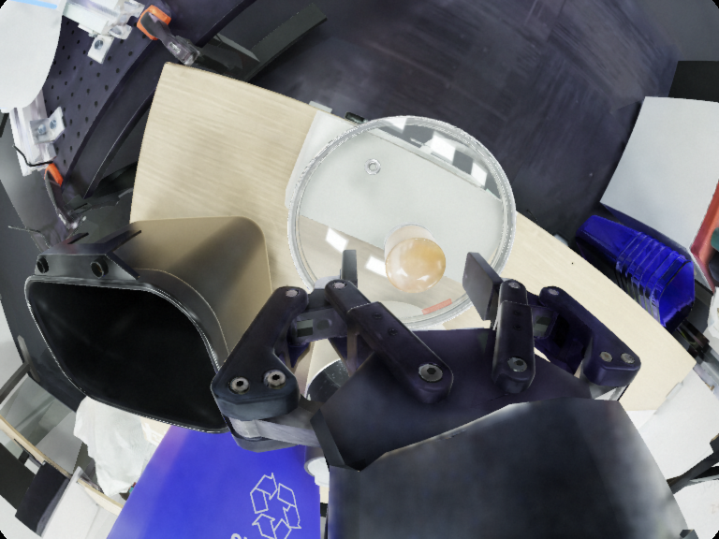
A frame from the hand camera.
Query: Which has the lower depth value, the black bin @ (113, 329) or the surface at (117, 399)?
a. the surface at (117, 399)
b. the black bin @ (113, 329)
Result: a.
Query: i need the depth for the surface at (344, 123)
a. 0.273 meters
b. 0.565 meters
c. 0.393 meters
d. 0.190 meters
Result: d.
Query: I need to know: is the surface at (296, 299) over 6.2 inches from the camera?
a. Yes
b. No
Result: b.
